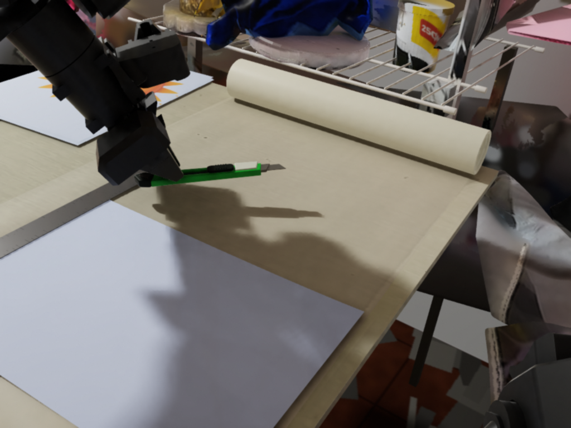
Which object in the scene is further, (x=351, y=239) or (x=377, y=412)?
(x=377, y=412)

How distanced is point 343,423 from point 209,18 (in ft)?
3.148

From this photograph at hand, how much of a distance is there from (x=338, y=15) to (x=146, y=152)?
1.793 ft

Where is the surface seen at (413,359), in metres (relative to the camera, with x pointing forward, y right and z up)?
(1.630, 0.344, -0.392)

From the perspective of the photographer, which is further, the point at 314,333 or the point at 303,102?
the point at 303,102

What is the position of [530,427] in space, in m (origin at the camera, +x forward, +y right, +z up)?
(0.261, 0.106, -0.092)

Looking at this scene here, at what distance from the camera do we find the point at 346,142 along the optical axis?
0.807 m

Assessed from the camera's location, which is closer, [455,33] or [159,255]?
[159,255]

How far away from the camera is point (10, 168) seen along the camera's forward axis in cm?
66.4

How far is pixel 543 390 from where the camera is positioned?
0.257m

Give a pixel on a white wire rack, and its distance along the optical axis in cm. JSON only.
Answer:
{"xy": [478, 88], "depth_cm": 85.8}

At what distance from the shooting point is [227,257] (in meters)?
0.559

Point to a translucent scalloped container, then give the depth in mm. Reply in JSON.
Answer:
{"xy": [193, 30], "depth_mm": 971}

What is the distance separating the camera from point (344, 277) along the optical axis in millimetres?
552

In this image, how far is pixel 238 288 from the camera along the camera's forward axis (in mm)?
521

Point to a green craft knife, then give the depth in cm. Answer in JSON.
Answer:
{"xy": [188, 175], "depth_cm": 61.8}

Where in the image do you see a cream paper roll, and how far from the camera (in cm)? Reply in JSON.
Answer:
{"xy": [451, 143], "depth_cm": 73.8}

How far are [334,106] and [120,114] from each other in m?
0.340

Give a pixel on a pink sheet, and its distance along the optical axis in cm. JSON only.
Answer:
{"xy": [549, 31], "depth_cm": 82.1}

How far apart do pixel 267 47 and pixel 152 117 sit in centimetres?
43.7

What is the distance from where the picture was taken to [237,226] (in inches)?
23.90

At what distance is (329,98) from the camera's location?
2.646 ft
